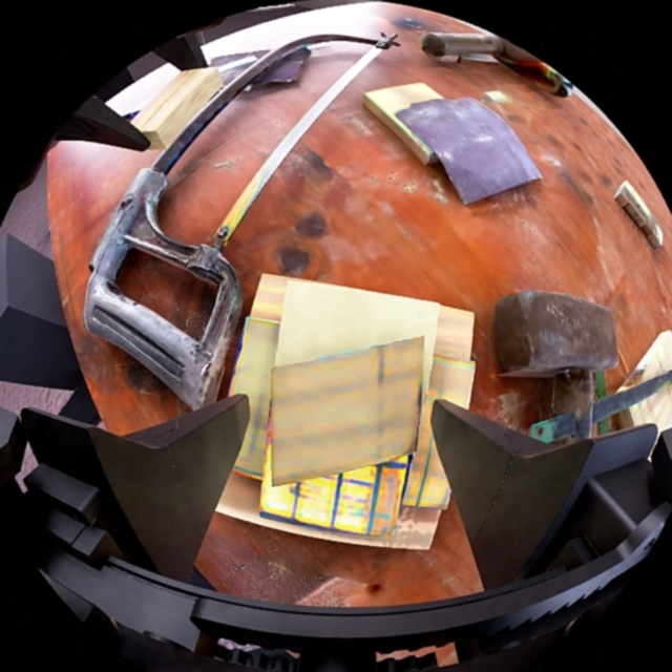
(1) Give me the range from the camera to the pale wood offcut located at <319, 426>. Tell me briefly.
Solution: The distance between the lens and the pale wood offcut located at <319, 426> is 0.105m.
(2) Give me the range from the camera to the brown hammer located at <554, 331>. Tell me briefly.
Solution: The distance between the lens and the brown hammer located at <554, 331> is 0.130m.
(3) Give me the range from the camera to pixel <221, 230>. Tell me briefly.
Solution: The distance between the lens and pixel <221, 230> is 0.171m.
